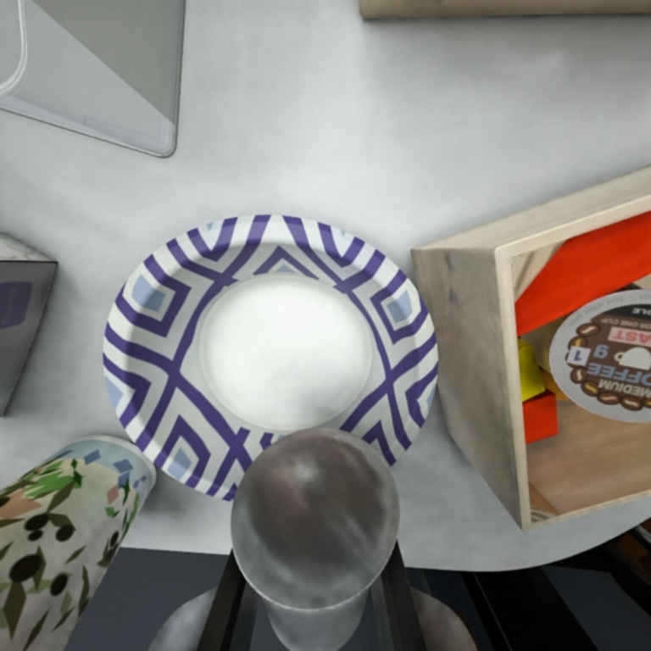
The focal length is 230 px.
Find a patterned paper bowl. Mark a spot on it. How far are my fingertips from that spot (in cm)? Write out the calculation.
Where the fingertips would meet: pixel (317, 517), depth: about 8.8 cm
Patterned paper bowl: pixel (347, 329), depth: about 13.5 cm
Forward = object depth - fingertip depth = 13.5 - 8.8 = 4.7 cm
Right of the fingertips: about 1.6 cm
Down from the fingertips: about -7.2 cm
Distance = sqrt(forward^2 + right^2 + down^2) = sqrt(4.7^2 + 1.6^2 + (-7.2)^2) = 8.7 cm
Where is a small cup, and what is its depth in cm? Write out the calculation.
Position in the image: (319, 538)
Opposite edges: (233, 500), (382, 570)
Apparent size = sqrt((382 - 233)^2 + (570 - 500)^2) = 165 px
True size: about 4.3 cm
Depth = focal length * true size / apparent size = 230 * 4.3 / 165 = 6.0 cm
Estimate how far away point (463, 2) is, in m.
0.090
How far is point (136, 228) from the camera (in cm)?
11.4
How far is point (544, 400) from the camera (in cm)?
11.9
